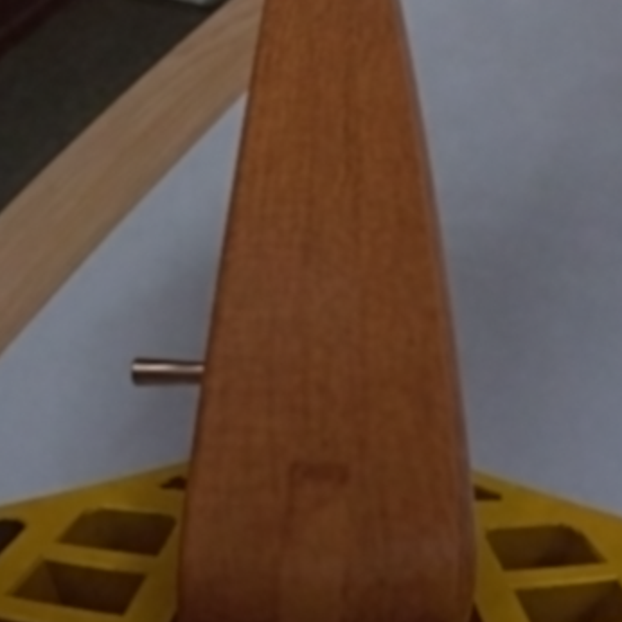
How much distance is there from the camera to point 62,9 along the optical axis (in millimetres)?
1645

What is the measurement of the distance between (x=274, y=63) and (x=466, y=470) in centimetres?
5.5

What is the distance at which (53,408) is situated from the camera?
0.226 meters

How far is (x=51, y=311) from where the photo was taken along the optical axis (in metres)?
0.251

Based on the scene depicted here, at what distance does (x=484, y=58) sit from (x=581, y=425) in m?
0.181

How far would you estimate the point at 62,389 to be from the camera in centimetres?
23.0

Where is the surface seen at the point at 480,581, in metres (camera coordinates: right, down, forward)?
(0.016, 0.026, 0.060)

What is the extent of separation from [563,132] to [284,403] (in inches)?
9.68

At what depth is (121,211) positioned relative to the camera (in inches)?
11.95

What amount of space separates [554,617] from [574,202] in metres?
0.204

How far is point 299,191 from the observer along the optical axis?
6.7 cm

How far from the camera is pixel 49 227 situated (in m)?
0.306

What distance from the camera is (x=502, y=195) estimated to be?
247mm

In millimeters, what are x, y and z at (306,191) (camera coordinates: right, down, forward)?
(0, -12, 67)

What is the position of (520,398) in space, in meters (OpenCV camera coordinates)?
(0.064, 0.027, 0.202)

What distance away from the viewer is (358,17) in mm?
89

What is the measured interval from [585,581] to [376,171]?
4.6cm
